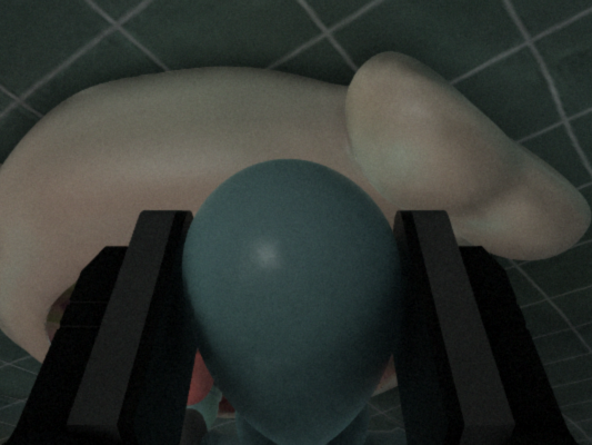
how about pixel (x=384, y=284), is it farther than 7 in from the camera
no
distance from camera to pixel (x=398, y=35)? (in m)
About 0.179 m from the camera.
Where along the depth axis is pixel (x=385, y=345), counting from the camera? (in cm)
The depth is 8.1 cm.
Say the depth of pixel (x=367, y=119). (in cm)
That's 15.1 cm.
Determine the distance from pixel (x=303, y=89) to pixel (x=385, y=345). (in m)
It comes to 0.116 m.
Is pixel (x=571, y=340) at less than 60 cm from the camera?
yes
